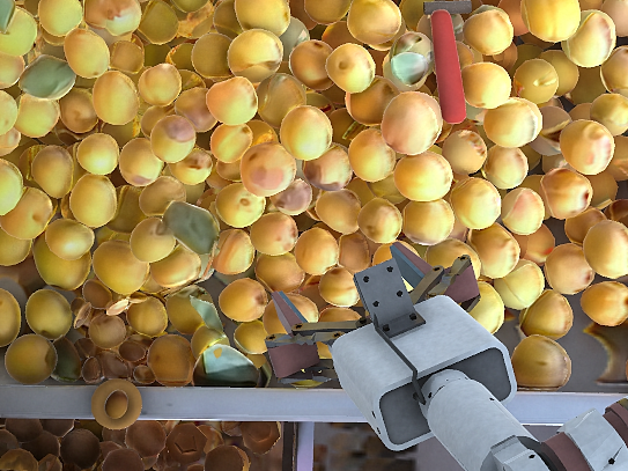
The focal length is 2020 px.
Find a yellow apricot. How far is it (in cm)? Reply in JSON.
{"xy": [31, 365], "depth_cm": 145.4}
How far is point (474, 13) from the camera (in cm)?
148.1
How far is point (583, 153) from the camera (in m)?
1.45
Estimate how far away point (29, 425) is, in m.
1.70
